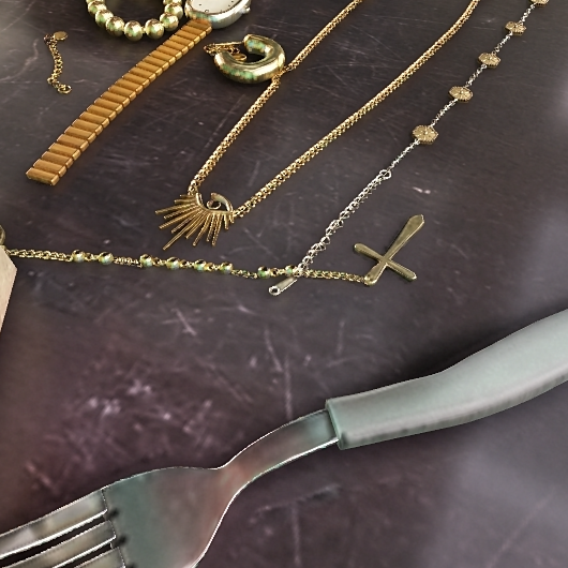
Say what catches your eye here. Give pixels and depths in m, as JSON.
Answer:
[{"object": "thick gold hoop", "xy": [232, 60], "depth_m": 0.188}, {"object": "gold chain", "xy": [57, 36], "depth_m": 0.205}, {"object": "grey handled fork", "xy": [140, 523], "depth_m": 0.101}, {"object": "gold eye pendant necklace", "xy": [199, 213], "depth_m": 0.152}]

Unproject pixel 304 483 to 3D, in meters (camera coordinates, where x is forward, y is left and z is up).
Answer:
(0.110, -0.004, -0.042)

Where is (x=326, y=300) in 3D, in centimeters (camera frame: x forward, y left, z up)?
(13.7, -1.1, -0.4)

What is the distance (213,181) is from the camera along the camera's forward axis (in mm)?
163

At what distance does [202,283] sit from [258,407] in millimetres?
38

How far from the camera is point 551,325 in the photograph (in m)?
0.124

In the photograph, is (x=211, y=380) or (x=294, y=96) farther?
(x=294, y=96)

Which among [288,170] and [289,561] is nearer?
[289,561]

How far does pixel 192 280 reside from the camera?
0.461 feet

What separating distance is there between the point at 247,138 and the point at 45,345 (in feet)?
0.295

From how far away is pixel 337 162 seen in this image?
169mm

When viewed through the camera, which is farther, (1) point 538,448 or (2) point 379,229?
(2) point 379,229

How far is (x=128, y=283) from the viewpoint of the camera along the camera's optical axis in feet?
0.459

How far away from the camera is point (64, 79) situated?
192mm

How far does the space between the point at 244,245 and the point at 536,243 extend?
83mm

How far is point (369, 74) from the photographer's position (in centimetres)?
19.7

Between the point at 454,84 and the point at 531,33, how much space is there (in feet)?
0.172

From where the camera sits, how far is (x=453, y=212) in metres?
0.156
